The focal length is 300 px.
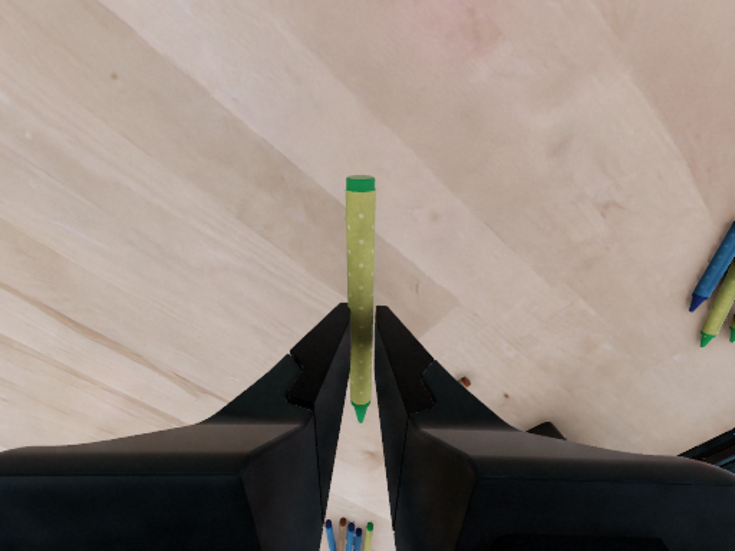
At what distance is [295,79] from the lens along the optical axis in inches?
5.93

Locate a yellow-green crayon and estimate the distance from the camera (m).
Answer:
(356, 240), 0.081 m

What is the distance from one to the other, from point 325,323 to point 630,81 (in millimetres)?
193

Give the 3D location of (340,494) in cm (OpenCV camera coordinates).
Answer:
(-2.7, 22.4, 31.0)

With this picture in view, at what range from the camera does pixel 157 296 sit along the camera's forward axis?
0.206 meters

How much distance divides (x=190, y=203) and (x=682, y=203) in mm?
289

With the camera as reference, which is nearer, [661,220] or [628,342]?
[661,220]

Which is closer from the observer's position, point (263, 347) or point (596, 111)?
point (596, 111)

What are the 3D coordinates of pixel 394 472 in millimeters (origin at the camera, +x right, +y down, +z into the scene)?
(6, 41, 64)

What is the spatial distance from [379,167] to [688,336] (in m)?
0.255

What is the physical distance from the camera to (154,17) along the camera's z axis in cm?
14.0

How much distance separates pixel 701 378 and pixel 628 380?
2.22 inches

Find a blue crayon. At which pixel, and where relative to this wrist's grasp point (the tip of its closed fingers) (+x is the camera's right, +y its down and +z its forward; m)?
[699,290], offset (0.218, -0.003, 0.097)

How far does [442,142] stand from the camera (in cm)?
16.3

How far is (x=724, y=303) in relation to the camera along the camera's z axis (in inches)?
7.86

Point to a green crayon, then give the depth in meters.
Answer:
(718, 316), 0.204 meters

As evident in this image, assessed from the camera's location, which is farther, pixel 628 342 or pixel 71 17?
pixel 628 342

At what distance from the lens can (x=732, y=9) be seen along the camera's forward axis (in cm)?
13.8

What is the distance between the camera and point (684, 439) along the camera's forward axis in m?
0.272

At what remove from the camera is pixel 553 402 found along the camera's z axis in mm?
251
